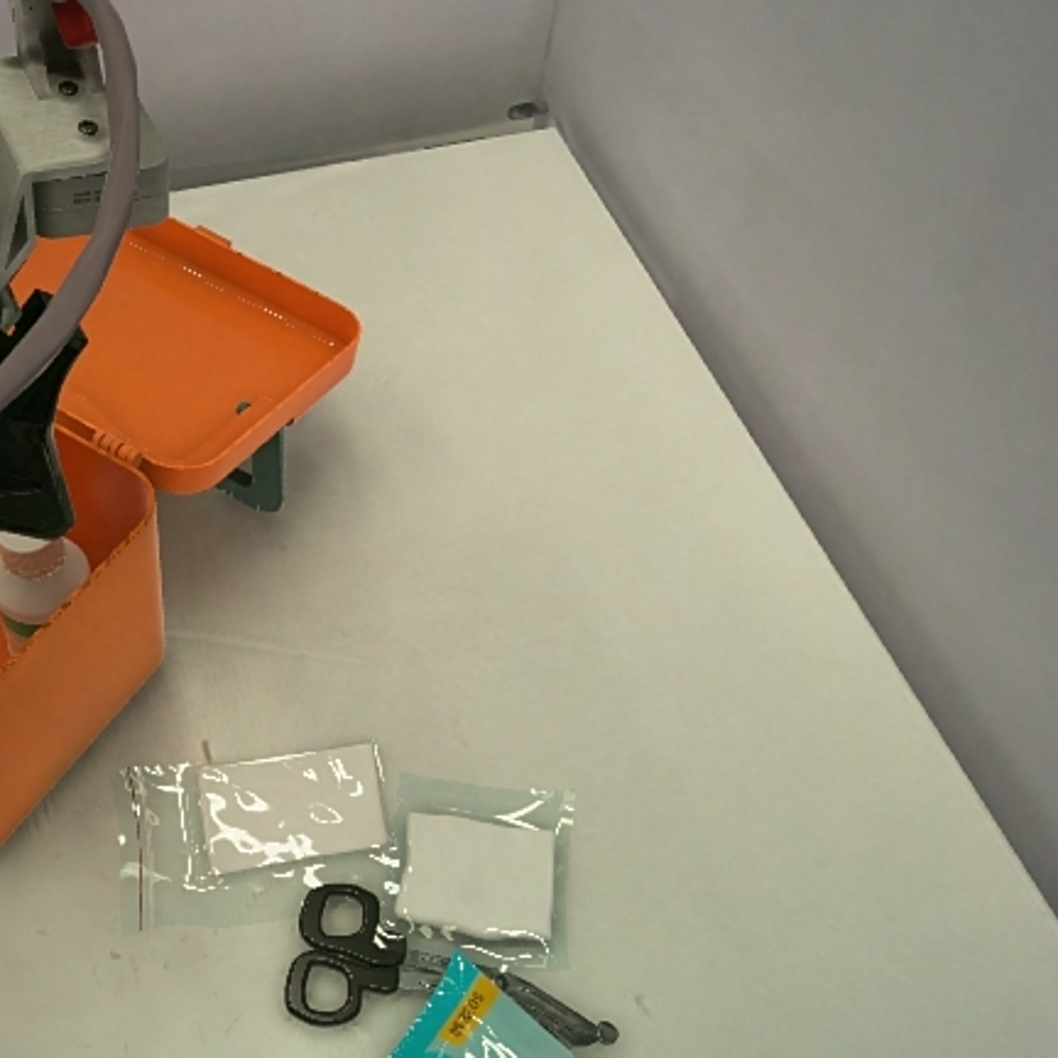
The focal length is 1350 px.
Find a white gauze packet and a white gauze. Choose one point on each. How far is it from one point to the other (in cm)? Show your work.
White gauze packet: at (442, 851), depth ≈ 61.9 cm
White gauze: at (273, 814), depth ≈ 62.9 cm
Difference in the image plane ≈ 8.0 cm
Depth difference = 62.9 − 61.9 = 1.0 cm
Distance = √(difference in the image plane² + depth difference²) = √(8.0² + 1.0²) = 8.1 cm
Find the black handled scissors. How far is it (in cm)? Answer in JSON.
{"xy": [368, 973], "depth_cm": 58.7}
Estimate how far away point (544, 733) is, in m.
0.673
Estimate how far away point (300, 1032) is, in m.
0.578
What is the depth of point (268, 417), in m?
0.628
